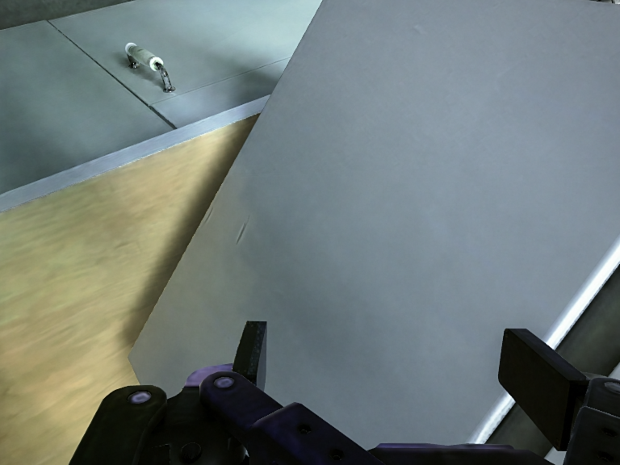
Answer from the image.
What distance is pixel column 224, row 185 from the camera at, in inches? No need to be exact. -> approx. 14 inches
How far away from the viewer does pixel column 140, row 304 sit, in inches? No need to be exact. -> approx. 17 inches
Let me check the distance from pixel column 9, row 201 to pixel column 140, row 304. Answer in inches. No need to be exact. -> approx. 6 inches
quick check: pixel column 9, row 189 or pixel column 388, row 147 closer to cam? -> pixel column 388, row 147
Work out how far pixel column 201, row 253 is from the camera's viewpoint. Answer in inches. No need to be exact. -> approx. 14 inches
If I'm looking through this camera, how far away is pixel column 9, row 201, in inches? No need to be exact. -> approx. 13 inches
